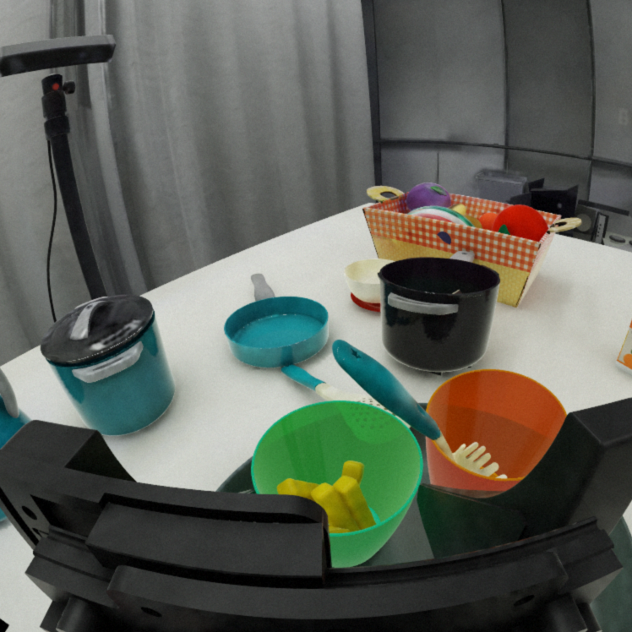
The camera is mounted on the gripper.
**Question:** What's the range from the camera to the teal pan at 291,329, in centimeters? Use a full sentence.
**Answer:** The teal pan at 291,329 appears at a camera distance of 41.3 centimeters.

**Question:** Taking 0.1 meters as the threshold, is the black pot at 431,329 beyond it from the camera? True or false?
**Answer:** true

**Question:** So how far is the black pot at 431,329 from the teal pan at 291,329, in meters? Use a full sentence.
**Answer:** distance from the black pot at 431,329 to the teal pan at 291,329 is roughly 0.176 meters

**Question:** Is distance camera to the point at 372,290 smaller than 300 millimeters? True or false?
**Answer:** false

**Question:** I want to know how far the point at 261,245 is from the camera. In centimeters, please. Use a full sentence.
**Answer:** The distance from the camera to the point at 261,245 is 70.0 centimeters.

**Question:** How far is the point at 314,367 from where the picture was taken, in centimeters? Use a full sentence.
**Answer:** The point at 314,367 has a depth from the camera of 35.5 centimeters.

